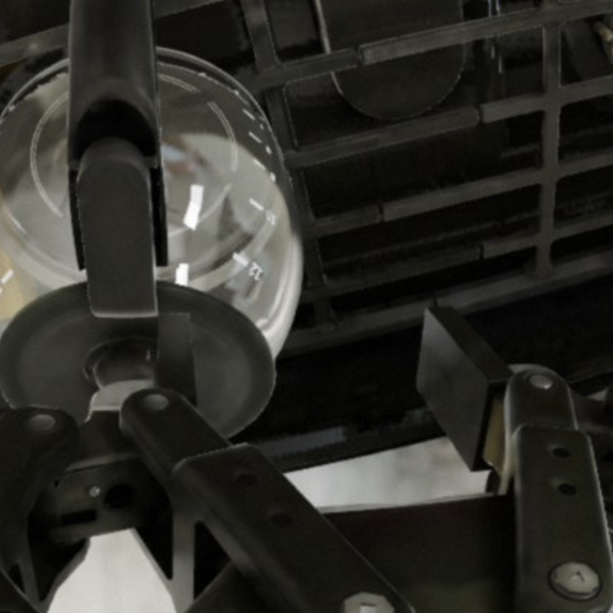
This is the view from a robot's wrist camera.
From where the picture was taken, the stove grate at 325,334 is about 18.9 in away.
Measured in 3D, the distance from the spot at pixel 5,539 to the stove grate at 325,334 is 15.6 in.
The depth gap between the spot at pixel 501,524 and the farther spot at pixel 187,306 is 5.4 in.
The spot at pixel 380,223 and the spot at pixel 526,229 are 4.1 in apart.
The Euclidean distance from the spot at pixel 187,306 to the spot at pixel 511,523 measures 6.2 in.
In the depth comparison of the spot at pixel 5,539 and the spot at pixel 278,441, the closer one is the spot at pixel 5,539.
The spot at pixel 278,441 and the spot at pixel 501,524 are 15.3 in apart.
